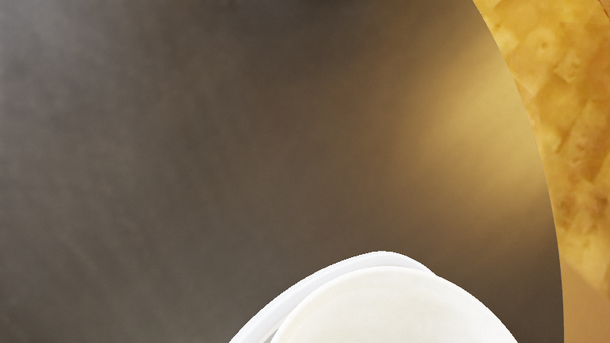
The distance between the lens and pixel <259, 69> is 16.3 in.
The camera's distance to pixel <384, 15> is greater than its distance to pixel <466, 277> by 4.0 in.
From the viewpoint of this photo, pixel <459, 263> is 15.5 in away.
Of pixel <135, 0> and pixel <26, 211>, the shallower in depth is pixel <26, 211>.
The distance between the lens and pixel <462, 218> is 16.2 in.
